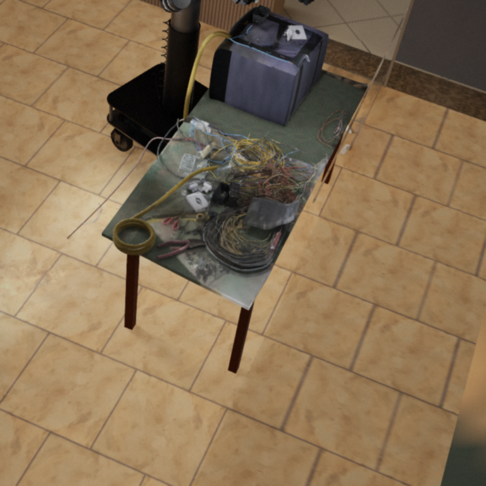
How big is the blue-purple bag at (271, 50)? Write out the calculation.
Real size ≈ 53.8 cm
Opposite edges: (248, 113), (285, 17)
Size in the image = √((285 − 248)² + (113 − 17)²) = 103 px
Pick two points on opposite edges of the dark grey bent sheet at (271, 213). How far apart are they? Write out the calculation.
Real size ≈ 22.7 cm
Opposite edges: (246, 212), (294, 215)
Size in the image = √((294 − 246)² + (215 − 212)²) = 48 px
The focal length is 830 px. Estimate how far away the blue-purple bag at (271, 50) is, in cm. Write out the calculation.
Depth = focal length × real size / size in the image = 830 × 53.8 / 103 = 433.5 cm
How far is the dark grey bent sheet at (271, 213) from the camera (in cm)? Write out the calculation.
Depth = focal length × real size / size in the image = 830 × 22.7 / 48 = 392.5 cm
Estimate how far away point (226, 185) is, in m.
3.944
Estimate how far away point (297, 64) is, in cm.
410.8
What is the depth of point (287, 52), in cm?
415.9
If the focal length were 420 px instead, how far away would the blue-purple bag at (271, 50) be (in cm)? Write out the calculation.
Depth = focal length × real size / size in the image = 420 × 53.8 / 103 = 219.4 cm
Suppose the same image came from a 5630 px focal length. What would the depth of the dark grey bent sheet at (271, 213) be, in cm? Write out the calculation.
Depth = focal length × real size / size in the image = 5630 × 22.7 / 48 = 2662.5 cm
